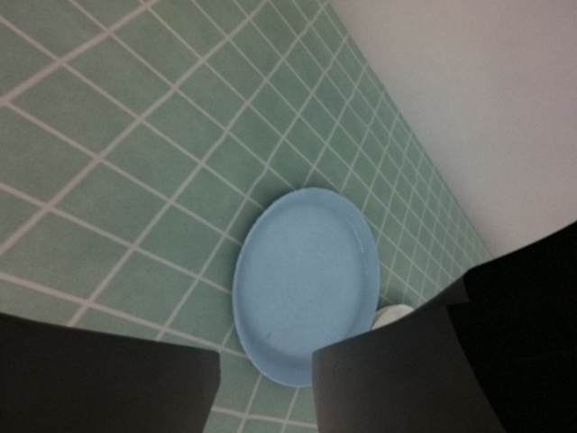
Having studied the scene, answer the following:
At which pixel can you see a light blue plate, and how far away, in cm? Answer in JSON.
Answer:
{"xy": [299, 284], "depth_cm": 20.1}

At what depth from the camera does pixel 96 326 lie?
124 millimetres

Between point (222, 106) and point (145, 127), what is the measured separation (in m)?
0.064

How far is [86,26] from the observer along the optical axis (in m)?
0.131

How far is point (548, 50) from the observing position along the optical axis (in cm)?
22.4

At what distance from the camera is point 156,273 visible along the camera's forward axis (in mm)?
142

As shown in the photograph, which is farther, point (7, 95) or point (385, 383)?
point (7, 95)

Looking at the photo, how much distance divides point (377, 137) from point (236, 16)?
0.225 meters

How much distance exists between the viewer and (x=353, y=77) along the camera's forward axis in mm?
286

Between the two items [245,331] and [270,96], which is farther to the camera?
[270,96]

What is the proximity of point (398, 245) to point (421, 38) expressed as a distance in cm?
27.9

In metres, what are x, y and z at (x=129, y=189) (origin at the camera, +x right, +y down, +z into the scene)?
(-0.109, -0.018, 0.138)

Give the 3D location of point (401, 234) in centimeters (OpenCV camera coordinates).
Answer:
(17.8, 2.8, 31.9)

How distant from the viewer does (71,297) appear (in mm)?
119

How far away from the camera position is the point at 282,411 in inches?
7.28

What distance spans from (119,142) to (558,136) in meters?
0.519

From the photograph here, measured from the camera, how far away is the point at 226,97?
18.1 centimetres

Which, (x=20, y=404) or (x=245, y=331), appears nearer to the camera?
(x=20, y=404)
